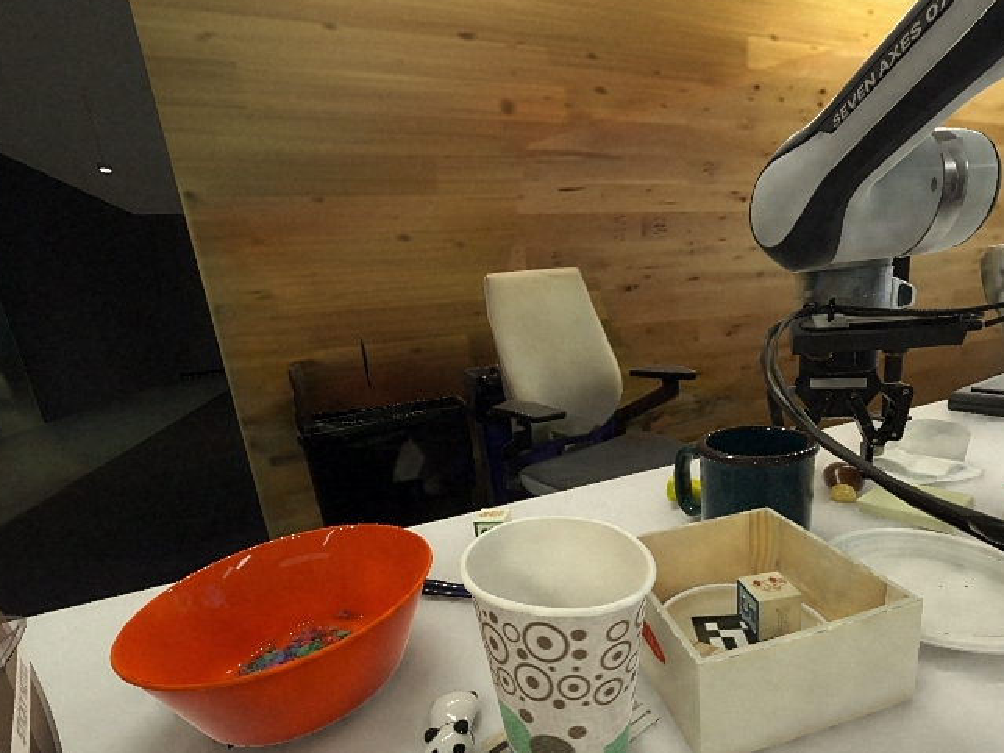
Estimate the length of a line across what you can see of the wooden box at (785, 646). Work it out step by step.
Real span ≈ 15.1 cm
Edges: (742, 512), (813, 731)
Span in pixels = √((813 − 742)² + (731 − 512)²) = 230 px
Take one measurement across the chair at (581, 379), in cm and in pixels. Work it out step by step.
Real span ≈ 57.3 cm
Edges: (502, 385), (696, 372)
Span in pixels = √((696 − 502)² + (385 − 372)²) = 194 px
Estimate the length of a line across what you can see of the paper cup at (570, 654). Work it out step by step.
Real span ≈ 7.2 cm
Edges: (491, 677), (641, 634)
Span in pixels = √((641 − 491)² + (677 − 634)²) = 156 px
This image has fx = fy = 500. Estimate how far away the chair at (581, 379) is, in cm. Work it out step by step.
Distance from the camera = focal length × real span ÷ span in pixels = 500 × 57.3 ÷ 194 = 147.7 cm
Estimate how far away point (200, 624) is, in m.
0.336
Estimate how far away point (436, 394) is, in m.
1.972
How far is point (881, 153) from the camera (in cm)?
30.6
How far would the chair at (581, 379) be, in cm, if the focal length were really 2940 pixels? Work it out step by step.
Distance from the camera = focal length × real span ÷ span in pixels = 2940 × 57.3 ÷ 194 = 868.4 cm
